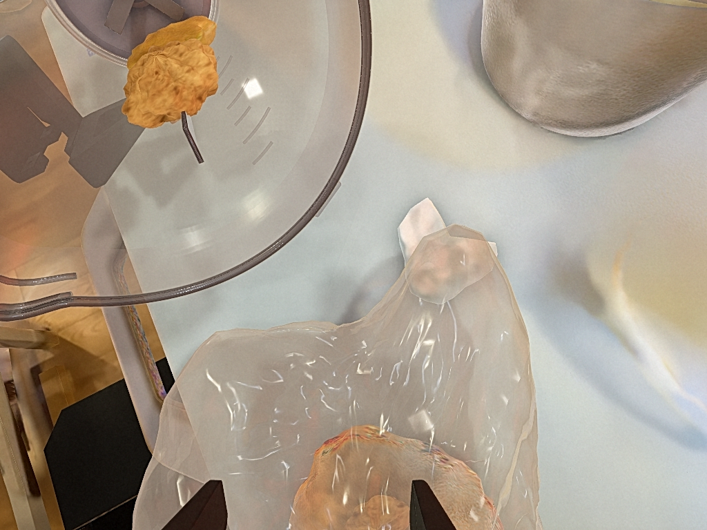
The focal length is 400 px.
Compared with the fingertips, the point at column 143, row 30 sits off to the side by 11.2 centimetres to the left.
Before approaching the point at column 210, row 35, the arm must first move 6.9 centimetres to the left and 12.4 centimetres up.
Relative to the end effector, the point at column 497, row 39 falls on the right.
